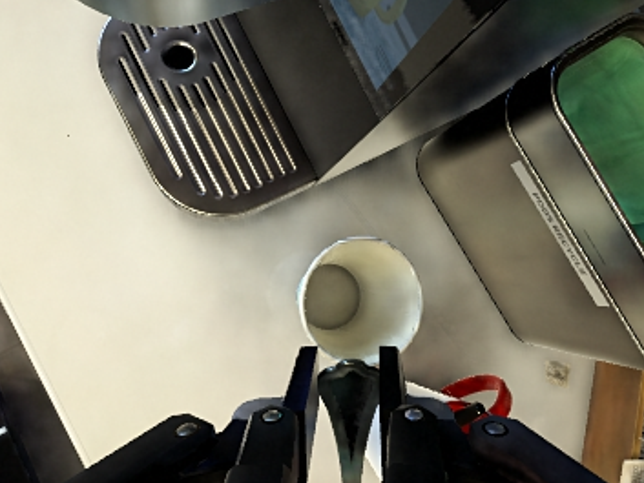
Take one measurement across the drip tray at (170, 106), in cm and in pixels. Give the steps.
True span ≈ 12.0 cm
Edges: (133, 140), (266, 74)
Span in the image = √((266 - 133)² + (140 - 74)²) = 148 px
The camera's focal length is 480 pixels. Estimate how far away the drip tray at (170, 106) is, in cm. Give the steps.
Distance from the camera = focal length · true span / span in the image = 480 · 12.0 / 148 = 38.9 cm
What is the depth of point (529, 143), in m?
0.318
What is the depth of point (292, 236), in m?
0.438
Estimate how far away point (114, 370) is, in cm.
37.7
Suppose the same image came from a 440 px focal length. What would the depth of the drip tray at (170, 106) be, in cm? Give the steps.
Distance from the camera = focal length · true span / span in the image = 440 · 12.0 / 148 = 35.7 cm
